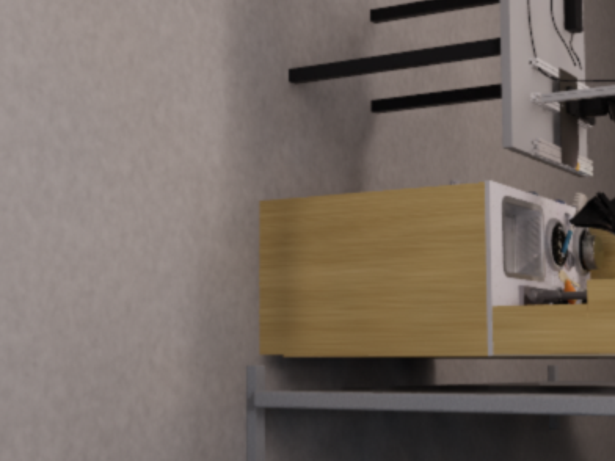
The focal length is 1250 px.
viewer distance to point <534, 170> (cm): 479
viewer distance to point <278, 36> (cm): 322
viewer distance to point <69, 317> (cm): 247
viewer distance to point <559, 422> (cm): 478
